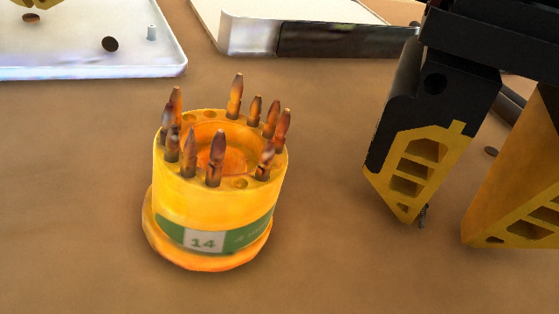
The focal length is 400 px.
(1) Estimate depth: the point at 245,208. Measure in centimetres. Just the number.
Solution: 11.3
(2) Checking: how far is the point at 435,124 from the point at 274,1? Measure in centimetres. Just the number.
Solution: 26.1
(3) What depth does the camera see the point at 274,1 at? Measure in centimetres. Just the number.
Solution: 33.7
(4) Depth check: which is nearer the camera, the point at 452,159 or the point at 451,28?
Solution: point at 451,28
